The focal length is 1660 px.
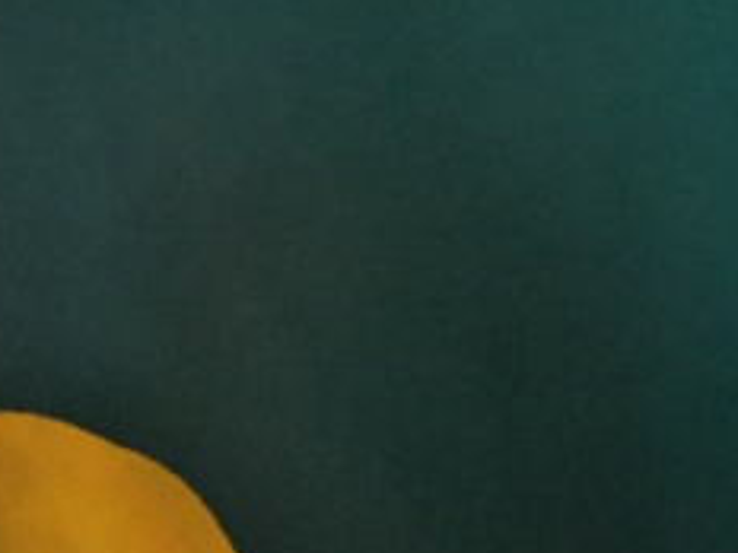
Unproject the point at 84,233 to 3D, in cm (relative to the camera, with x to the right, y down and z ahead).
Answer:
(-2.2, -0.3, 12.6)

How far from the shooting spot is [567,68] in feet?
0.495

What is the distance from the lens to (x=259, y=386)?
13.3 cm

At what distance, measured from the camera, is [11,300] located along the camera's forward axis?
123 millimetres

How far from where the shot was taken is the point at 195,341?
0.130 metres

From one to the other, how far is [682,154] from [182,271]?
0.171ft

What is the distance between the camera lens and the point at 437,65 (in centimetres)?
14.4

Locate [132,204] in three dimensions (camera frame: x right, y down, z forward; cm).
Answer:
(-1.8, -0.6, 12.8)

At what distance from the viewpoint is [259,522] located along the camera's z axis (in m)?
0.132

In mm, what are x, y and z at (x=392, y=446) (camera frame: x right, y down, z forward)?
(2, 14, 138)

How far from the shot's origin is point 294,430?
0.134 metres

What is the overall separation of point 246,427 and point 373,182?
2.4 centimetres

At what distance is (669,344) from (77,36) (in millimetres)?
62

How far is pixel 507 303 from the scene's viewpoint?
14.5 cm

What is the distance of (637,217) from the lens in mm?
154
